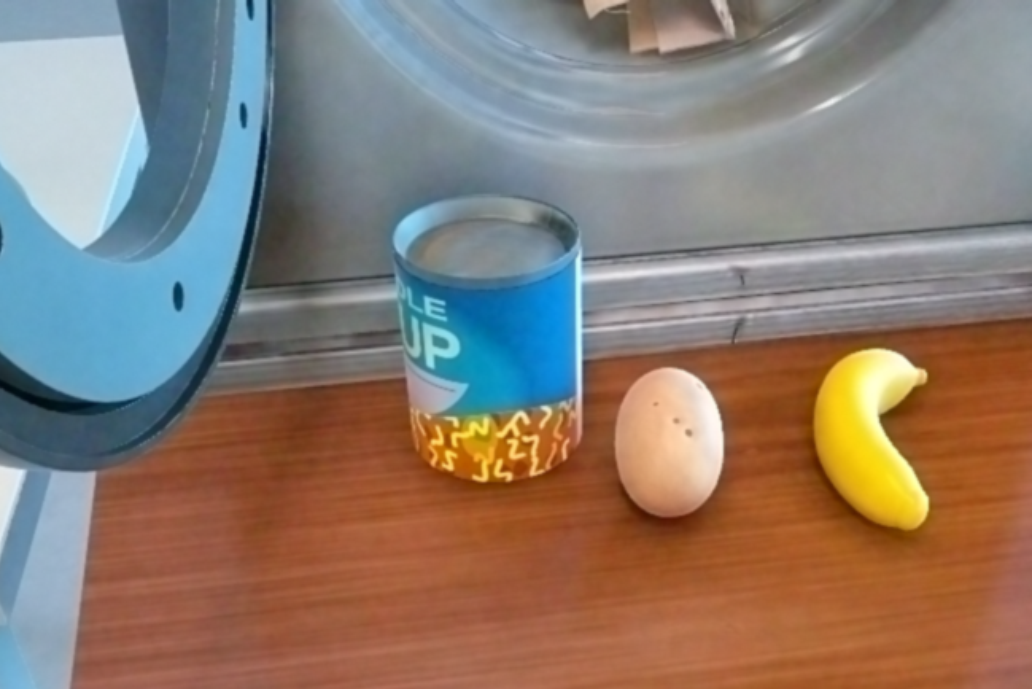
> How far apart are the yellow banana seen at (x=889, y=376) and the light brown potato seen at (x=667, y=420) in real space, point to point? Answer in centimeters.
~10.0cm
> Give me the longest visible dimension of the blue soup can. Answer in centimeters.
~10.3cm
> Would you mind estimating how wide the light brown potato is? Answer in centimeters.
~3.6cm
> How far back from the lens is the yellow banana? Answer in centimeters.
~42.7cm
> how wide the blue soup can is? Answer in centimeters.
~6.1cm
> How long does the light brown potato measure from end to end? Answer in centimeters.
~5.3cm
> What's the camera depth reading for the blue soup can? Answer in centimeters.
~36.9cm
